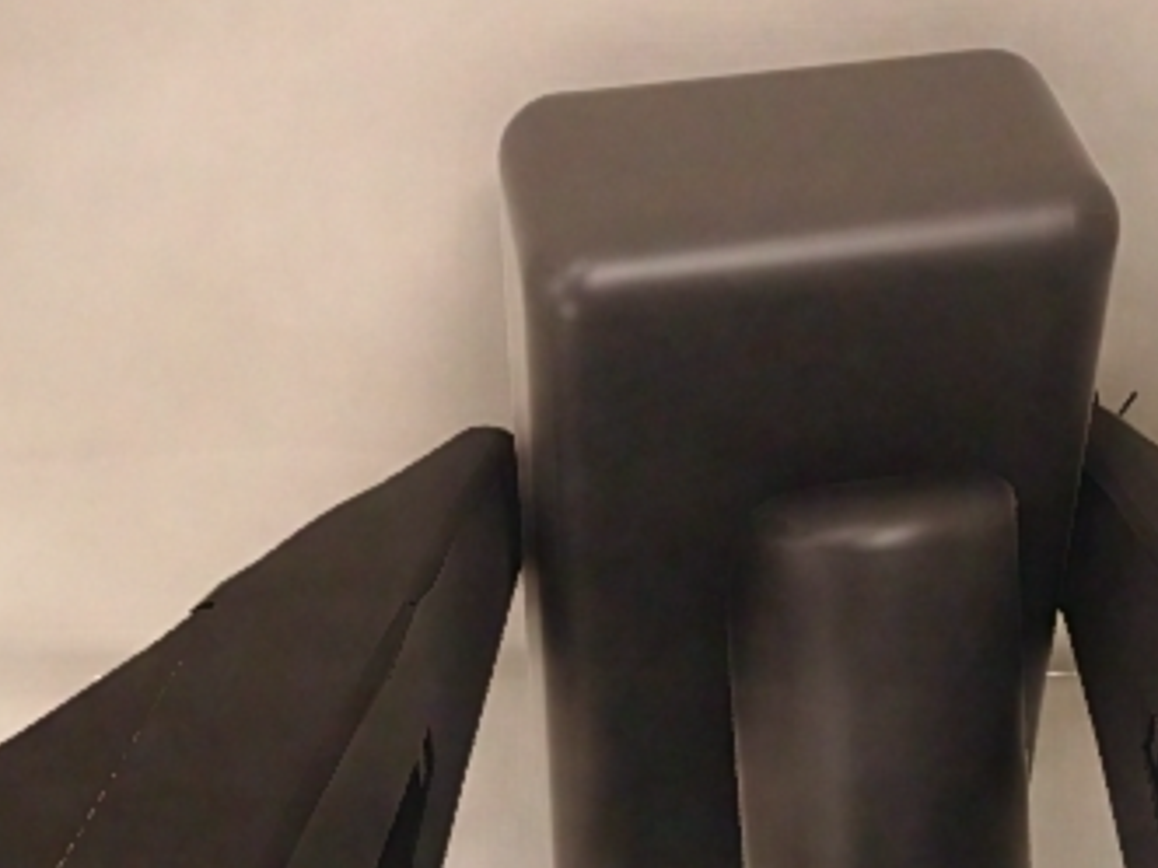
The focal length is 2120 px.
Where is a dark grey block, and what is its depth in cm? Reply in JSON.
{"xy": [848, 516], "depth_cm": 12.0}
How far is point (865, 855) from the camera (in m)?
0.123
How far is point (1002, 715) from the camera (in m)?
0.125
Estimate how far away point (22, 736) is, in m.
0.099
